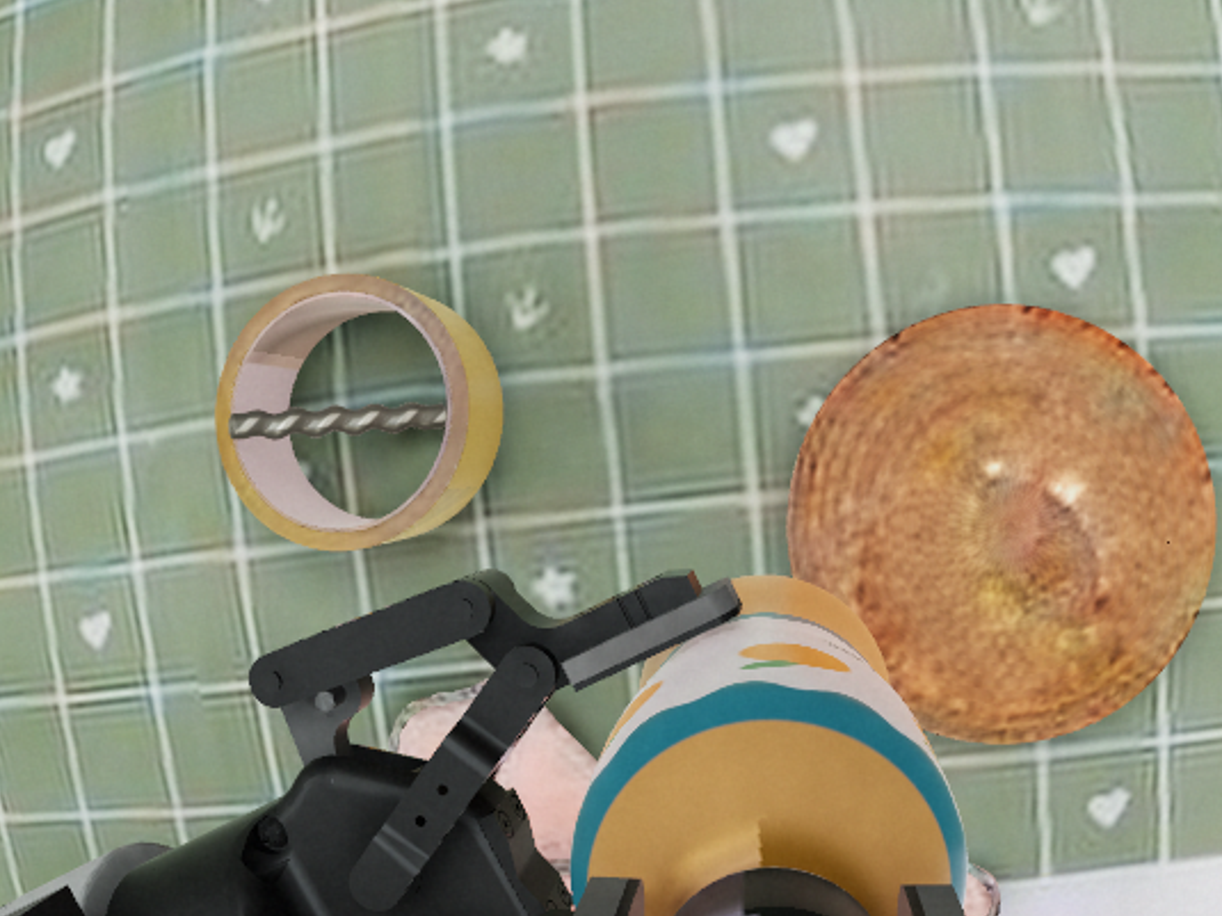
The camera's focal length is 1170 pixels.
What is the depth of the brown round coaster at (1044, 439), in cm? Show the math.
Physical span: about 15.5 cm
Opposite edges: (870, 350), (1151, 681)
Span in pixels = sqrt((1151 - 870)^2 + (681 - 350)^2) = 434 px
Distance from the camera = focal length * physical span / span in pixels = 1170 * 15.5 / 434 = 41.8 cm
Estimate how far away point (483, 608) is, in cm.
23.6
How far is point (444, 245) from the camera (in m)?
0.394
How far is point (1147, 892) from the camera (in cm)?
42.2
